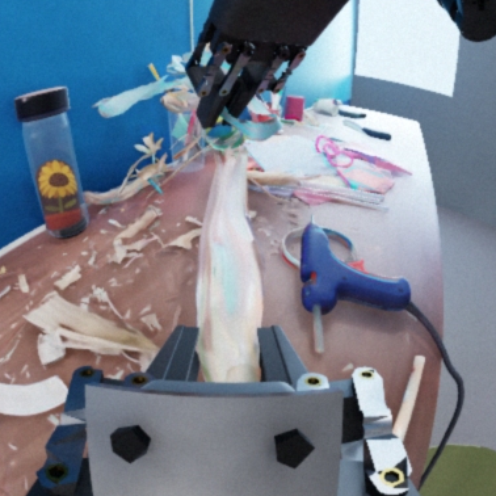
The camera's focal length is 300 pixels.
- the blue glue gun at (316, 295) forward separation from fingertips along the gripper's pointing direction: 99mm
- fingertip offset to the clear bottle at (55, 130): left: 200mm, up: 163mm, forward: 151mm
- the cream brown husk at (61, 319) L-R distance from jaws: left: 154mm
- gripper lateral delta to the blue glue gun at (316, 295): right: 76mm
